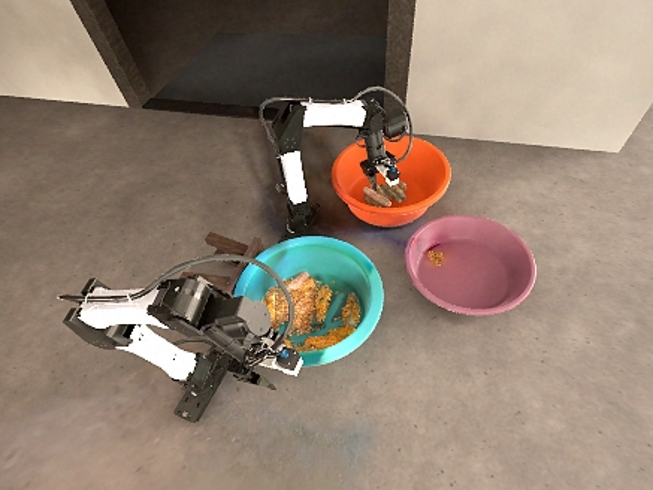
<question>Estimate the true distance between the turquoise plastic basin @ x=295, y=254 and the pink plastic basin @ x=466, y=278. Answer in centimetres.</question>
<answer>Estimated: 54 centimeters.</answer>
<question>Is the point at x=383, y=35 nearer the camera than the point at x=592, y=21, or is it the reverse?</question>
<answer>That's the point at x=592, y=21.</answer>
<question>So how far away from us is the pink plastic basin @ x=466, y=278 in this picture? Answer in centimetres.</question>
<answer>Somewhere near 114 centimeters.</answer>
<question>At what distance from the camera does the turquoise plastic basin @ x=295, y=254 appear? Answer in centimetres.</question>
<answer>The camera is 113 centimeters from the turquoise plastic basin @ x=295, y=254.</answer>
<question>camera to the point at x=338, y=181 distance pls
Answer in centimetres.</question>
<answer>That's 131 centimeters.</answer>
